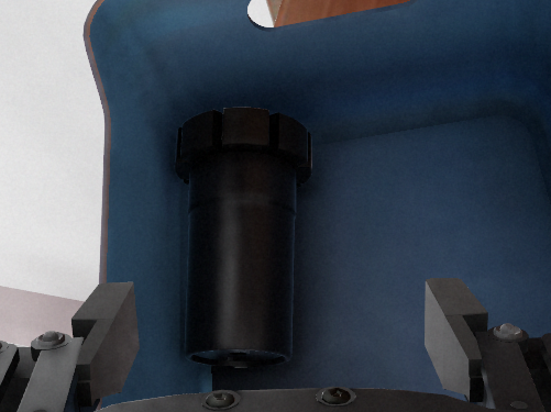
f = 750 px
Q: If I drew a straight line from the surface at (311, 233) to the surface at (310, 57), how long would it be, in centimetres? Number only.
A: 7.3
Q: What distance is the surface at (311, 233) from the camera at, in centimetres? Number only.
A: 31.8
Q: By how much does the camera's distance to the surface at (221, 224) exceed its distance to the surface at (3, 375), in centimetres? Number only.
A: 16.1
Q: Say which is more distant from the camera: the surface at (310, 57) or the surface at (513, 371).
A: surface at (310, 57)
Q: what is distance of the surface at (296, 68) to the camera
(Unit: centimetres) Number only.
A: 30.3
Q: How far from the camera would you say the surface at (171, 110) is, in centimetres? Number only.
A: 31.0
